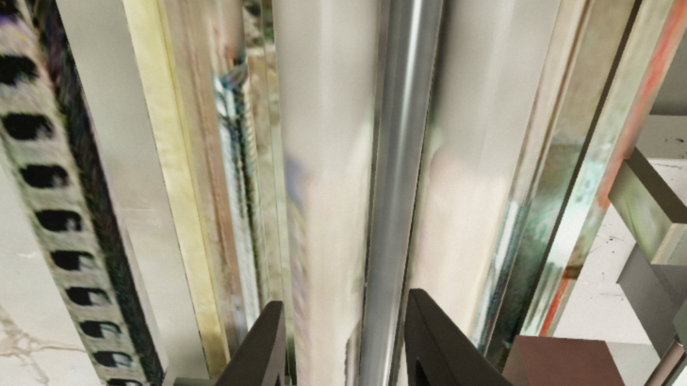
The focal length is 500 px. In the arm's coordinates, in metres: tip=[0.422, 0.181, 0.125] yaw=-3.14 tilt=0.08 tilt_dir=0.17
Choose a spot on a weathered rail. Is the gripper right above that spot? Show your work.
Weathered rail: at (643, 66)
Going straight down, the gripper lands at: (355, 150)
Offset right in the picture ≈ 0.205 m
Offset up in the picture ≈ -0.048 m (measured parallel to the ground, though from here the point appears above the landing spot)
Picture right, in the arm's axes = (cos(yaw), sin(yaw)) = (cos(-3.14), sin(-3.14)) = (-1.000, -0.002)
Picture up, in the arm's axes = (-sin(yaw), cos(yaw)) = (0.002, -1.000)
Move = offset right × picture right + offset up × picture up = 0.205 × (-1.000, -0.002) + (-0.048) × (0.002, -1.000) = (-0.205, 0.048) m
Target = tip + move = (0.422, 0.181) + (-0.205, 0.048) = (0.217, 0.229) m
Distance to move = √((-0.205)² + 0.048²) = 0.211 m
Lined up (within 0.02 m)? 0.211 ≥ 0.02, so no
